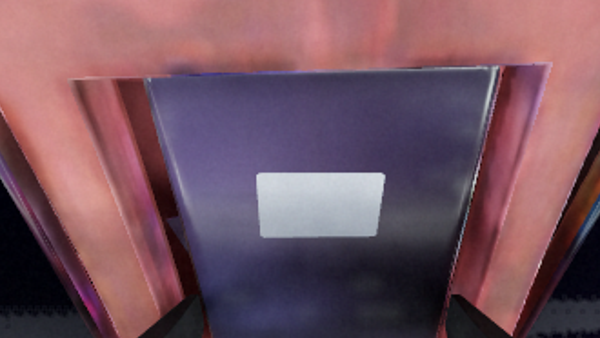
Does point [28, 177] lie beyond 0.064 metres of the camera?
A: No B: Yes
B
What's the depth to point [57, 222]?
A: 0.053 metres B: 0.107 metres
B
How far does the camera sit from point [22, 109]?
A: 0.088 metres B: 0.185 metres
A
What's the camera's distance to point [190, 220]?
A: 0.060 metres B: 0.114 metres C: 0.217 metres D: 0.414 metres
B
